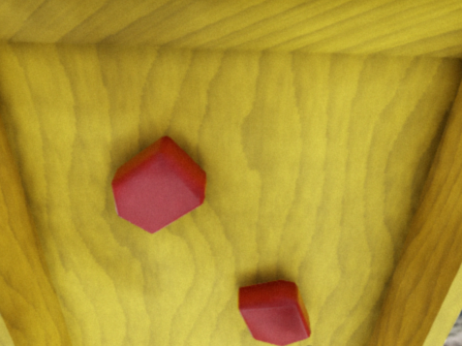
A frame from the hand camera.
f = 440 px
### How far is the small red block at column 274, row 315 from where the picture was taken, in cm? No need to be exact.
10 cm

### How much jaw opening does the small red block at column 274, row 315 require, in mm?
15 mm

